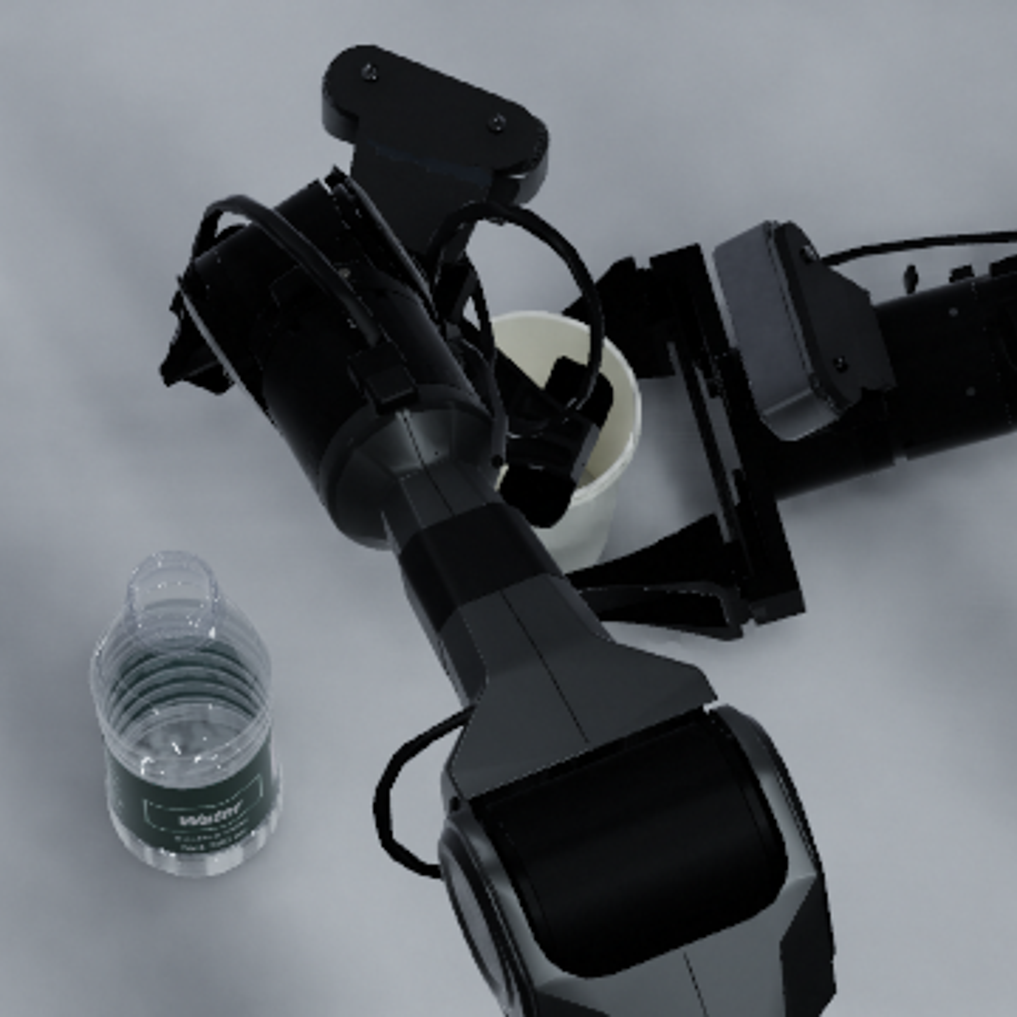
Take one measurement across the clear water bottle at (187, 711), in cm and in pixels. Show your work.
Real span: about 5.8 cm
Opposite edges: (99, 720), (271, 704)
Apparent span = sqrt((271 - 99)^2 + (720 - 704)^2) = 173 px
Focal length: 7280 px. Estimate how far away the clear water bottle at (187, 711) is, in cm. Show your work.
Depth = focal length * real span / apparent span = 7280 * 5.8 / 173 = 244.1 cm
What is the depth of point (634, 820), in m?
2.055
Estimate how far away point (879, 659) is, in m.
2.569
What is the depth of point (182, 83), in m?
2.697
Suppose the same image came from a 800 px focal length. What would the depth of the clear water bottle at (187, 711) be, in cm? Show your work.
Depth = focal length * real span / apparent span = 800 * 5.8 / 173 = 26.8 cm
